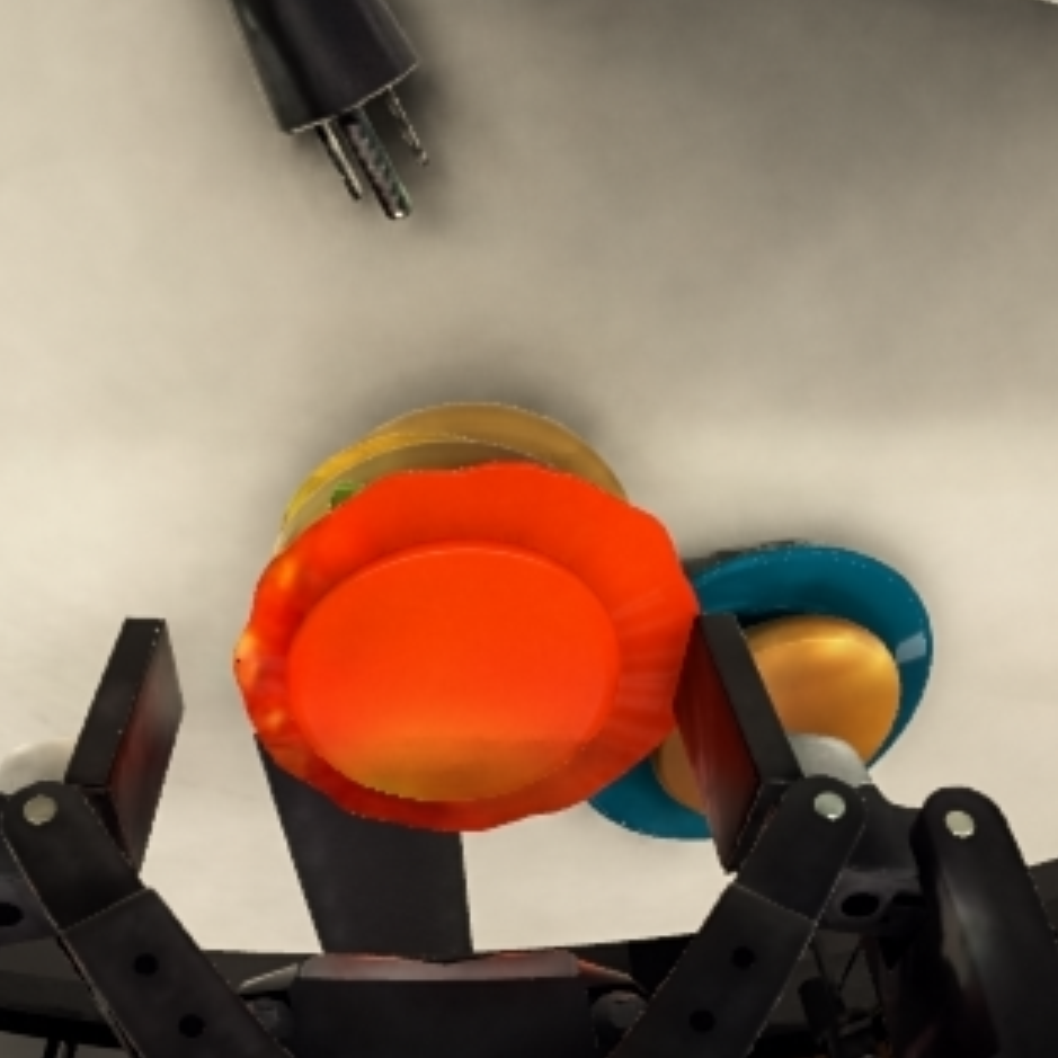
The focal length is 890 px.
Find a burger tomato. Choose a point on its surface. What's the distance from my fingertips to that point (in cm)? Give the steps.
Where the fingertips would meet: pixel (429, 617), depth ≈ 15.6 cm
Burger tomato: pixel (495, 596), depth ≈ 13.2 cm
Ahead = object depth - fingertip depth = 13.2 - 15.6 = -2.4 cm
Right of the fingertips ≈ 0.9 cm
Down from the fingertips ≈ -0.7 cm
Distance = √(ahead² + right² + down²) = √((-2.4)² + 0.9² + (-0.7)²) = 2.7 cm
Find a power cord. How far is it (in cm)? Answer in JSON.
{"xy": [305, 55], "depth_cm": 12.3}
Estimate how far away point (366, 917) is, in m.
0.259
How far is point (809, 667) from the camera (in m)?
0.184
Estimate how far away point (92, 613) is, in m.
0.202
